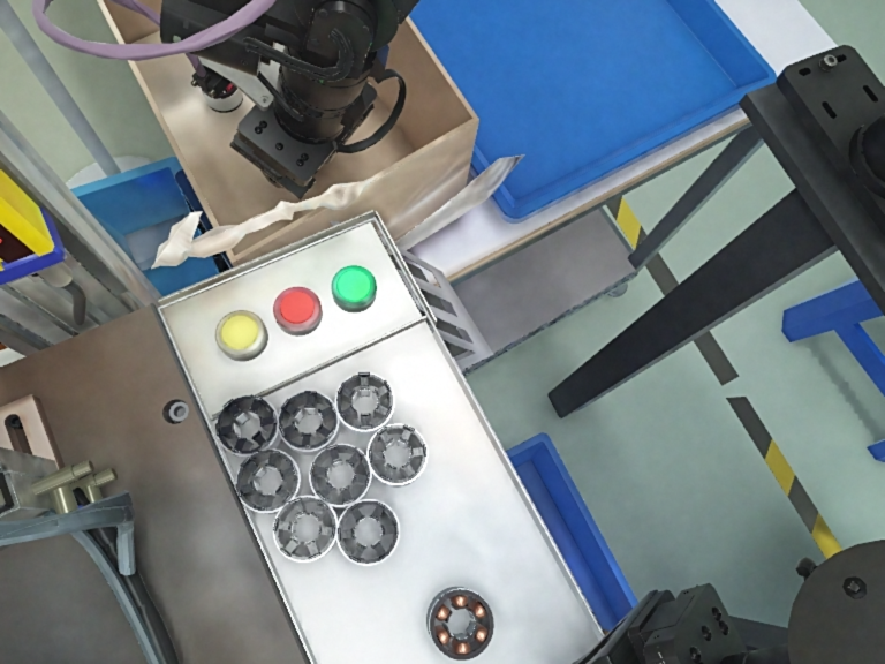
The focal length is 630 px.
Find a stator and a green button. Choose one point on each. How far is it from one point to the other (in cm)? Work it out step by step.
Stator: pixel (443, 639), depth: about 33.6 cm
Green button: pixel (361, 286), depth: about 40.5 cm
Offset across the image: about 20.0 cm
Depth offset = 40.5 - 33.6 = 6.9 cm
Distance = sqrt(offset across the image^2 + depth offset^2) = sqrt(20.0^2 + 6.9^2) = 21.2 cm
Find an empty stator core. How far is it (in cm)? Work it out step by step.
Position in the image: (264, 504)
Edge pixels: (242, 501), (294, 460)
Size in the image = sqrt((294 - 242)^2 + (501 - 460)^2) = 66 px
Physical size: about 3.5 cm
Depth = focal length * physical size / size in the image = 630 * 3.5 / 66 = 33.4 cm
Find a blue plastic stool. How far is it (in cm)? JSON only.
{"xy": [838, 302], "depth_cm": 122.8}
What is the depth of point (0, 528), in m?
0.216
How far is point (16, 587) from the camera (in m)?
0.331
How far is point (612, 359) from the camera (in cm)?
93.6
